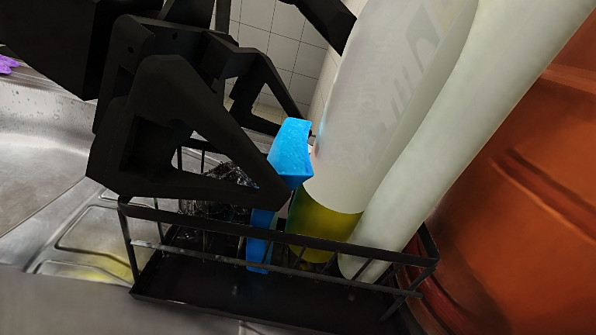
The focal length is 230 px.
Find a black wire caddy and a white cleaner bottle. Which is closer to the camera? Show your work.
Black wire caddy: at (306, 295), depth ≈ 22.2 cm
White cleaner bottle: at (487, 62), depth ≈ 9.7 cm
Comparison: 9.7 < 22.2
Answer: white cleaner bottle
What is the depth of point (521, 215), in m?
0.16
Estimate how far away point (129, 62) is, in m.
0.10
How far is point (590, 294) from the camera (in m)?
0.14
